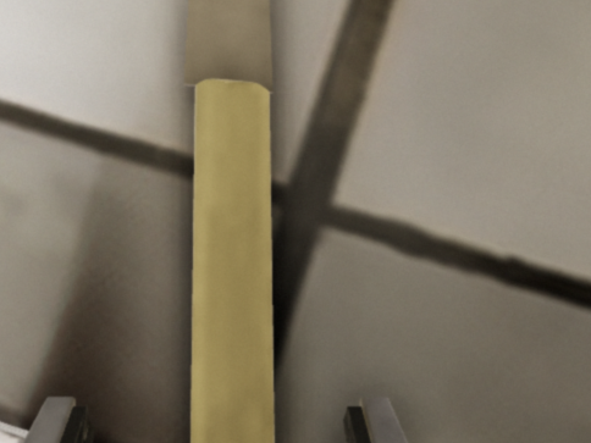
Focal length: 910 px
Query: Which is the closer of the two, the knife at x=246, y=396 or point x=522, y=127?
Result: The knife at x=246, y=396.
Query: Now find how far point x=381, y=70 is from the knife at x=246, y=396.
Result: About 68 mm.
Query: in the picture how much farther away point x=447, y=216 is than point x=239, y=398
Result: About 22 mm.
Query: Give me the range from the camera to point x=498, y=128.
Result: About 172 mm.
Query: What is the depth value of point x=381, y=70?
Result: About 174 mm.
